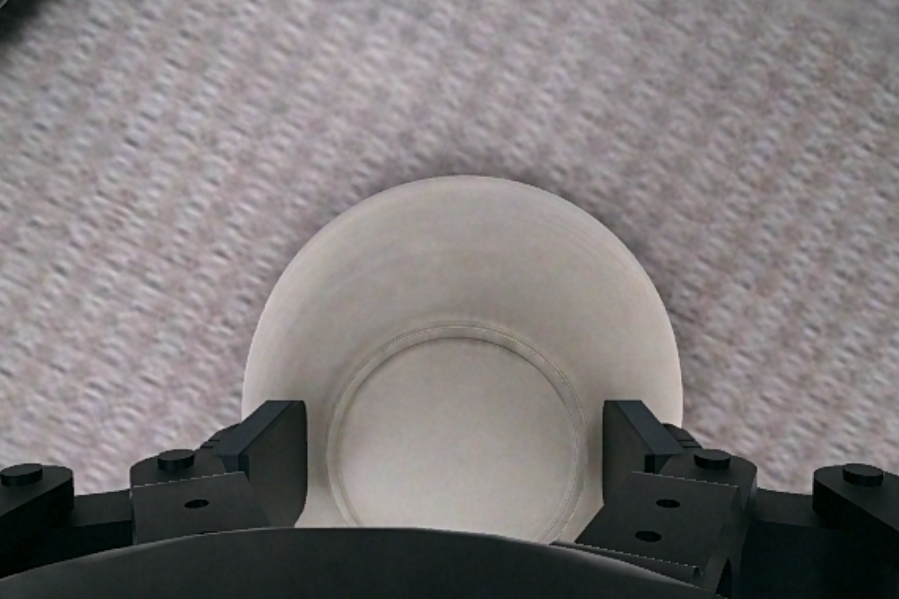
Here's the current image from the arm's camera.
on the wrist cam picture how far up or down is point column 115, row 130 from where the fingers aim
(in cm)
Up by 6.8 centimeters.
Along the tool's pointing axis, how far past the tip is point column 115, row 130 in cm?
5.9 centimeters.
Are the gripper fingertips closer than 5 centimeters to point column 641, row 243? Return a boolean.
False
